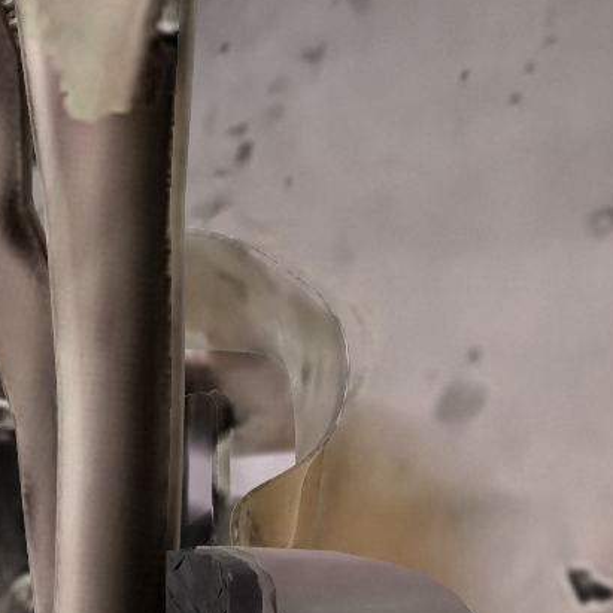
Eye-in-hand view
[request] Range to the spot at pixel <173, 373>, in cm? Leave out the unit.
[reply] 15.1
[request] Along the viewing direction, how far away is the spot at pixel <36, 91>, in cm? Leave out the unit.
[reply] 15.2
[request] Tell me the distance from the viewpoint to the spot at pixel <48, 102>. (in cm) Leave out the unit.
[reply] 15.1
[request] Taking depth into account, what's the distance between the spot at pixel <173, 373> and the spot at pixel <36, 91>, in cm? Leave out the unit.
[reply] 2.9
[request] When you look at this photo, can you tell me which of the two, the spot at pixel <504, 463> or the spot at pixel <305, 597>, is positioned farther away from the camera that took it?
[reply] spot at pixel <504, 463>
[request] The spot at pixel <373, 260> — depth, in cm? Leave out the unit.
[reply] 43.5
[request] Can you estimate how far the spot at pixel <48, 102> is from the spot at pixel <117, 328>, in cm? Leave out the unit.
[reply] 2.2
